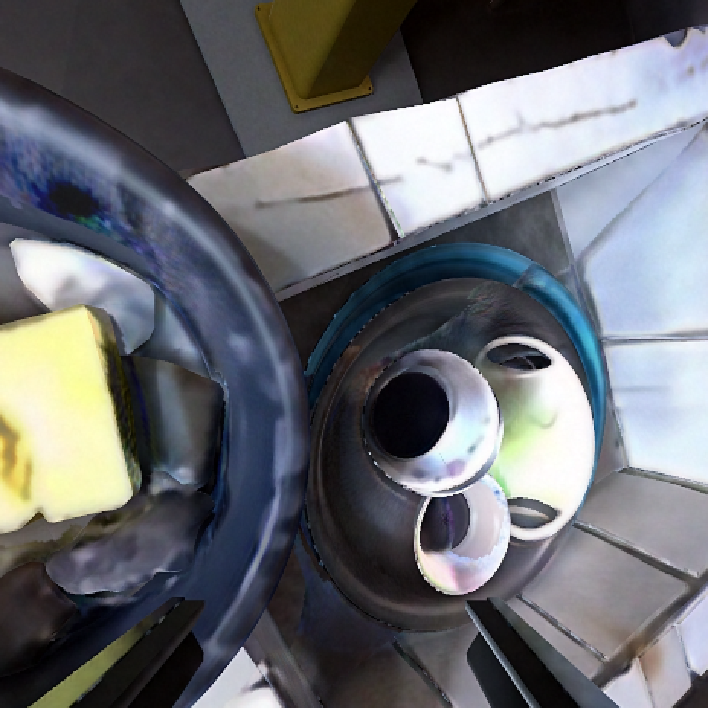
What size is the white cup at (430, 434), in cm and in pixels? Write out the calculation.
Real size ~ 15.1 cm
Edges: (430, 349), (430, 491)
Apparent size = 491 - 349 = 142 px
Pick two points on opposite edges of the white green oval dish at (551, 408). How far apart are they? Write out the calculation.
Real size ~ 24.4 cm
Edges: (524, 336), (552, 533)
Apparent size = sqrt((552 - 524)**2 + (533 - 336)**2) = 199 px
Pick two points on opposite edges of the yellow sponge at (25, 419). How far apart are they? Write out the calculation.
Real size ~ 8.3 cm
Edges: (4, 325), (49, 521)
Apparent size = sqrt((49 - 4)**2 + (521 - 325)**2) = 201 px
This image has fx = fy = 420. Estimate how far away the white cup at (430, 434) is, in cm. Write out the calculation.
Distance from the camera = focal length * real size / apparent size = 420 * 15.1 / 142 = 44.7 cm
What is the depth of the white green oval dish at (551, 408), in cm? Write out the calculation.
Distance from the camera = focal length * real size / apparent size = 420 * 24.4 / 199 = 51.5 cm
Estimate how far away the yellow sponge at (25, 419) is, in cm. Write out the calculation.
Distance from the camera = focal length * real size / apparent size = 420 * 8.3 / 201 = 17.3 cm
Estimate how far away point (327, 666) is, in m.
0.507
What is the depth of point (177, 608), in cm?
13.9
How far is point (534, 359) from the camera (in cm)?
52.7
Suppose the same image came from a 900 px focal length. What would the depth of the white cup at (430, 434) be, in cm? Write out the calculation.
Distance from the camera = focal length * real size / apparent size = 900 * 15.1 / 142 = 95.7 cm
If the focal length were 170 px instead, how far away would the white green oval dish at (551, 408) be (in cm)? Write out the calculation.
Distance from the camera = focal length * real size / apparent size = 170 * 24.4 / 199 = 20.8 cm
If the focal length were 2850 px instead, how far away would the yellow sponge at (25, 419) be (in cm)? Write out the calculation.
Distance from the camera = focal length * real size / apparent size = 2850 * 8.3 / 201 = 117.7 cm
